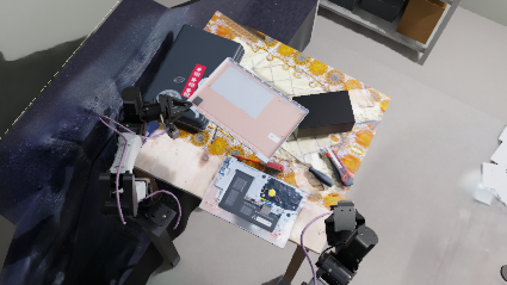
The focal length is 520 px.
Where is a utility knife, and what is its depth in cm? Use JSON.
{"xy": [347, 180], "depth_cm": 179.2}
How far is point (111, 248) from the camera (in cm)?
230.4
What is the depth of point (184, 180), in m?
1.856
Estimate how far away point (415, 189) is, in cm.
271.0
